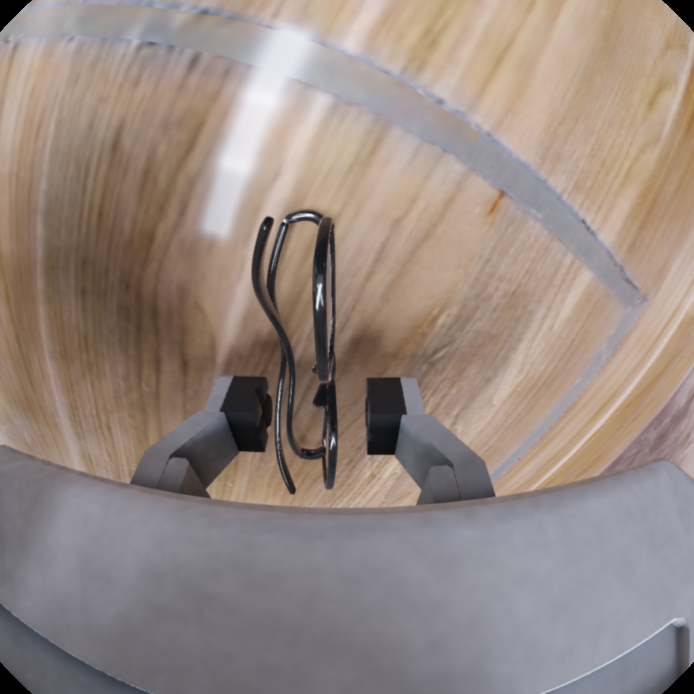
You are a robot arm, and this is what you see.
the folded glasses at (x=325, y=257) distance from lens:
8.9 cm
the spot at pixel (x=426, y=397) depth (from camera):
18.3 cm
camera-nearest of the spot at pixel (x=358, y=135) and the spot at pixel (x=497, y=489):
the spot at pixel (x=358, y=135)
